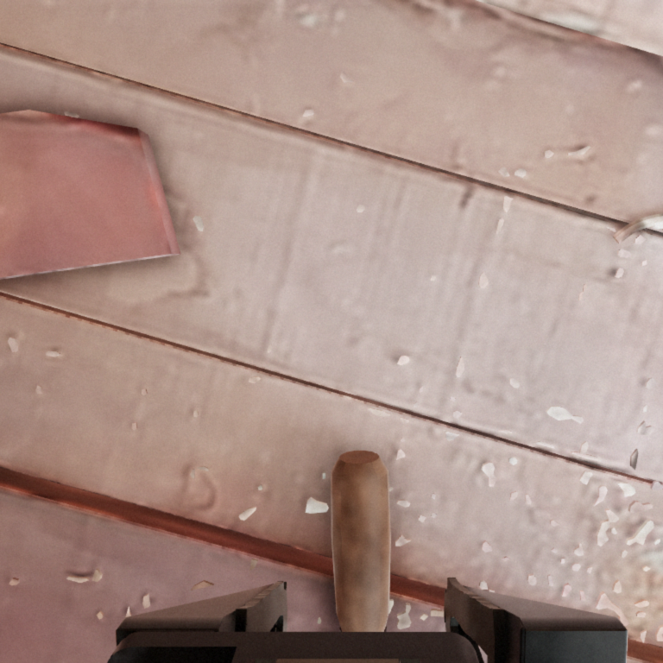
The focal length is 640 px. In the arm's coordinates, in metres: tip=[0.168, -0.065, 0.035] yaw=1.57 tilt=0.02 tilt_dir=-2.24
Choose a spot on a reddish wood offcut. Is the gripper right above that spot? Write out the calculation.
Reddish wood offcut: pixel (109, 198)
Spot straight below the gripper: (366, 578)
Offset right in the image ~ -0.089 m
Offset up in the image ~ 0.130 m
Image right, in the arm's axes = (cos(yaw), sin(yaw)) = (cos(1.57), sin(1.57)) = (0.001, 1.000)
Image up, in the arm's axes = (-sin(yaw), cos(yaw)) = (-1.000, 0.001)
Move = offset right * image right + offset up * image up = -0.089 * (0.001, 1.000) + 0.130 * (-1.000, 0.001) = (-0.130, -0.089) m
Goal = tip + move = (0.168, -0.065) + (-0.130, -0.089) = (0.038, -0.154) m
Length of the move = sqrt((-0.130)**2 + (-0.089)**2) = 0.158 m
Lined up (within 0.02 m)? 0.158 >= 0.02, so no
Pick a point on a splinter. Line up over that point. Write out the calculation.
Splinter: pixel (631, 229)
Spot straight below the gripper: (366, 578)
Offset right in the image ~ 0.094 m
Offset up in the image ~ 0.119 m
Image right, in the arm's axes = (cos(yaw), sin(yaw)) = (cos(1.57), sin(1.57)) = (0.001, 1.000)
Image up, in the arm's axes = (-sin(yaw), cos(yaw)) = (-1.000, 0.001)
Move = offset right * image right + offset up * image up = 0.094 * (0.001, 1.000) + 0.119 * (-1.000, 0.001) = (-0.119, 0.094) m
Goal = tip + move = (0.168, -0.065) + (-0.119, 0.094) = (0.049, 0.029) m
Length of the move = sqrt((-0.119)**2 + 0.094**2) = 0.152 m
Lined up already (within 0.02 m)? 0.152 >= 0.02, so no
